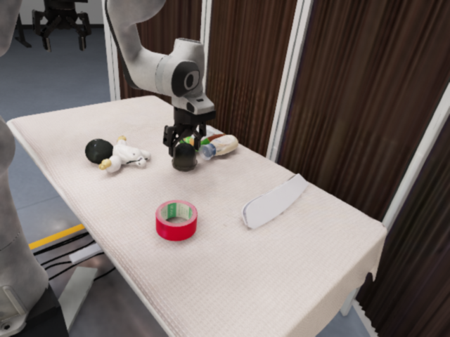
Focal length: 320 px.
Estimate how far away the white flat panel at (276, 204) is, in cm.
92.0
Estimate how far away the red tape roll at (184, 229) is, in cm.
74.1
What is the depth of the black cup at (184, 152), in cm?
103.7
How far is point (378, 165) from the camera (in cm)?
111.5
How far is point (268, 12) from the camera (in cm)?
122.3
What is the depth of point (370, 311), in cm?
127.3
